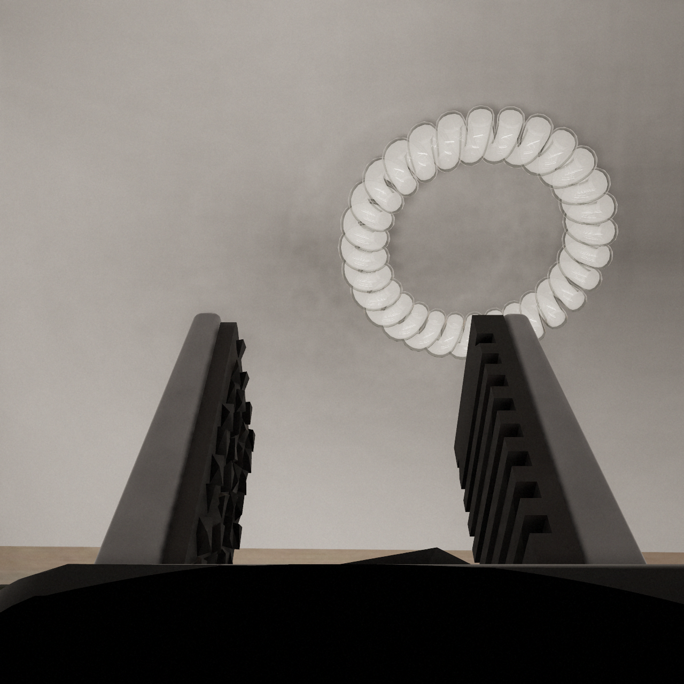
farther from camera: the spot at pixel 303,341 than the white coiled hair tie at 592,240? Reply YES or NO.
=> YES
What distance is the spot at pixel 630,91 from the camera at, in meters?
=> 0.118 m
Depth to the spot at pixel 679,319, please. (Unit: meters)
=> 0.146 m
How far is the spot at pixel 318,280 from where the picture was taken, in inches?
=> 5.6 in
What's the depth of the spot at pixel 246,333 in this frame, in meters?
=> 0.149 m
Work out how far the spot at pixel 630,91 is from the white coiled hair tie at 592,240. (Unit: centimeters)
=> 2.6 cm
